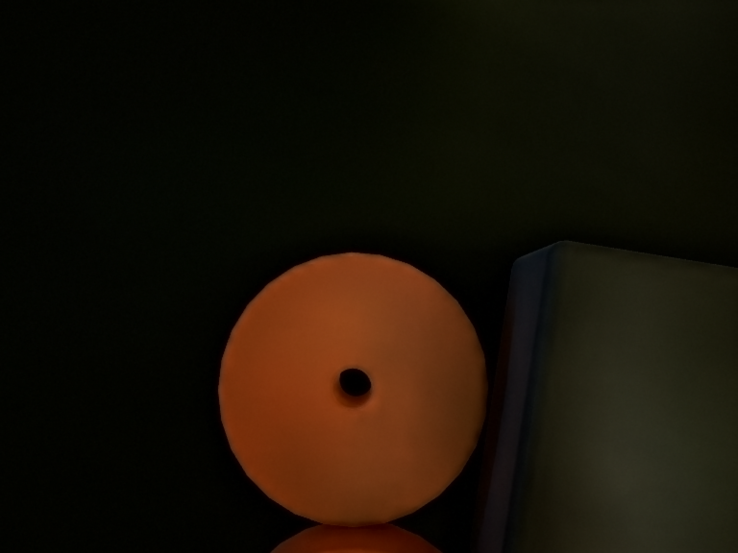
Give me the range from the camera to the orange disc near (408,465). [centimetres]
7.7 cm.
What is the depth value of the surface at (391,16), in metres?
0.092 m.
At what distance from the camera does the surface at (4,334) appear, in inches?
3.6 in.
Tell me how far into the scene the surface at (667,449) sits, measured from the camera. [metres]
0.064 m.
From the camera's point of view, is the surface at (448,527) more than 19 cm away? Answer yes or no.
No.
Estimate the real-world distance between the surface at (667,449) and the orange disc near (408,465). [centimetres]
3.1 cm.
